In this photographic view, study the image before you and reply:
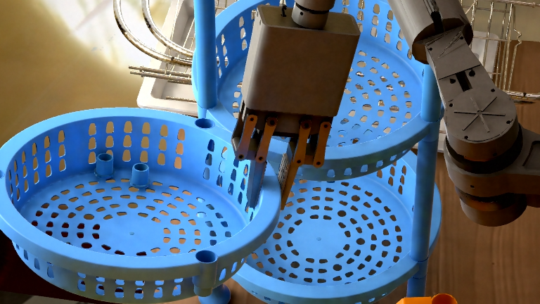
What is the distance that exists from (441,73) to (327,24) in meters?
0.232

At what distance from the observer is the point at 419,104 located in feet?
7.144

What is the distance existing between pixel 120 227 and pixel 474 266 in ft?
1.914

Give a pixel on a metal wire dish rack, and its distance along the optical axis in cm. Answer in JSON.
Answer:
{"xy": [512, 12], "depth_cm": 255.1}

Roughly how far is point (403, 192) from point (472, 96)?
0.766 m

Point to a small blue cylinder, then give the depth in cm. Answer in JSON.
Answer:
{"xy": [103, 169], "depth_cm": 201.2}

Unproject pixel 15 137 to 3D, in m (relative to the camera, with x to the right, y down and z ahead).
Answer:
(-0.260, -0.015, 1.957)

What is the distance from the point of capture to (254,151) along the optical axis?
1.898m

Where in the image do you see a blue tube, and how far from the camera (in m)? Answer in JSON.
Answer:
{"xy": [207, 93], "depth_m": 2.069}

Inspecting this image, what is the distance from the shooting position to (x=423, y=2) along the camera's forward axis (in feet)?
5.469

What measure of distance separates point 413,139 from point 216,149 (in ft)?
0.716

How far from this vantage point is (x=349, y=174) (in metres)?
2.101

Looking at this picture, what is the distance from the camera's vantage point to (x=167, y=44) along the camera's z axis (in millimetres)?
2456

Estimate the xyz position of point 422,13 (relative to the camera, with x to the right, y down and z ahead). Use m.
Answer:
(0.132, -0.120, 1.661)

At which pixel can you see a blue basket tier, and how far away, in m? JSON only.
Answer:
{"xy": [223, 261], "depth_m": 1.817}

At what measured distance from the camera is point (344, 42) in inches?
72.25

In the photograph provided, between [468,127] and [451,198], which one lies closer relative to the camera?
[468,127]

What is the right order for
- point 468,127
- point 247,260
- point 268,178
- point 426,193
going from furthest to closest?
point 247,260 > point 426,193 > point 268,178 > point 468,127

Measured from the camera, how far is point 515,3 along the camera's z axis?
2.547m

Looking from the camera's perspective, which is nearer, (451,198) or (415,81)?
(415,81)

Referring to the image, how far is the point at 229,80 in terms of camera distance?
86.84 inches
